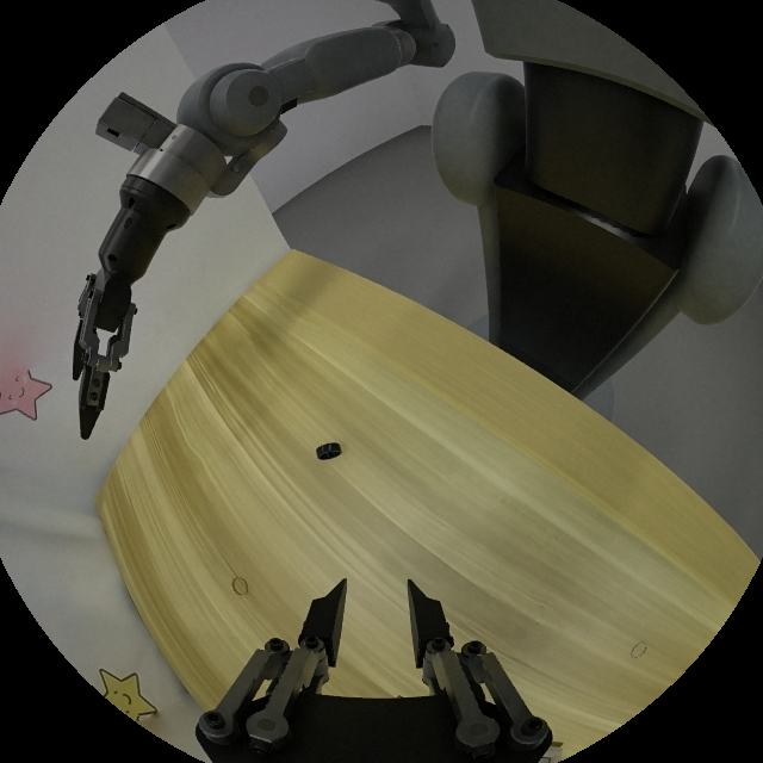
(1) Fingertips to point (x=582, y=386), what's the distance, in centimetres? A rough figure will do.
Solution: Approximately 41cm.
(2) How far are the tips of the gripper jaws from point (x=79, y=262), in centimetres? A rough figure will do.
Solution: Approximately 45cm.
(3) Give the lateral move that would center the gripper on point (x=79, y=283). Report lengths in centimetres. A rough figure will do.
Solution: Left 37cm.
